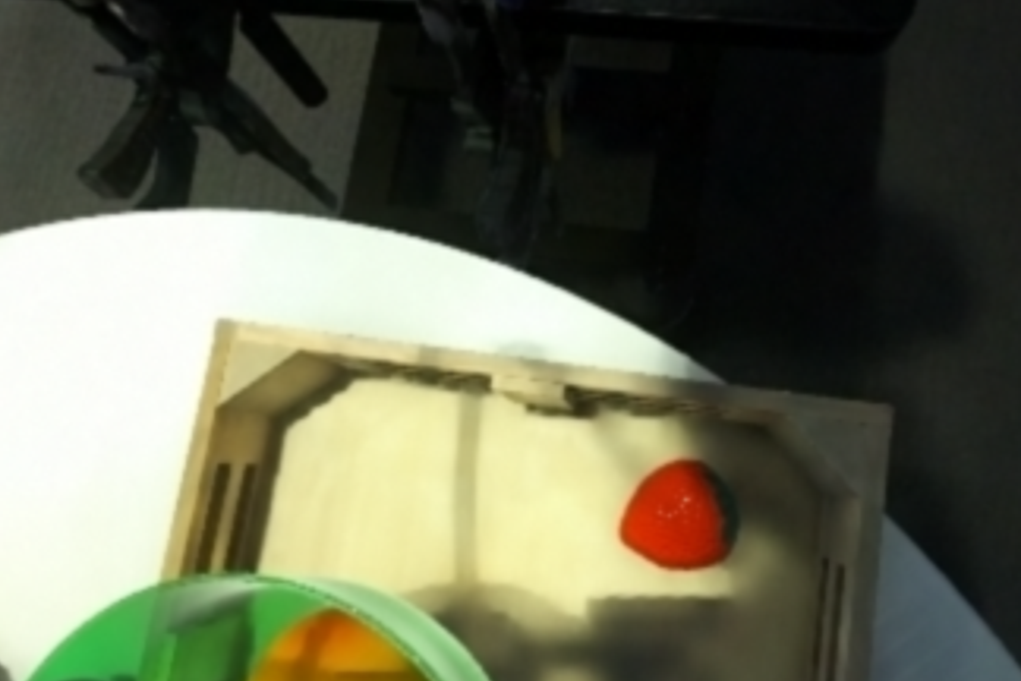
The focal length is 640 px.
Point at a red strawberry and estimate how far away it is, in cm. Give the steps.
Pixel: (663, 518)
Opposite edges: (637, 485), (730, 548)
Apparent size = sqrt((730 - 637)**2 + (548 - 485)**2) = 112 px
True size ~ 4.4 cm
Distance from the camera = focal length * true size / apparent size = 640 * 4.4 / 112 = 25.1 cm
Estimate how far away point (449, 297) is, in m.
0.327
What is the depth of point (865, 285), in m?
1.029
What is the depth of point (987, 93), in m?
1.048
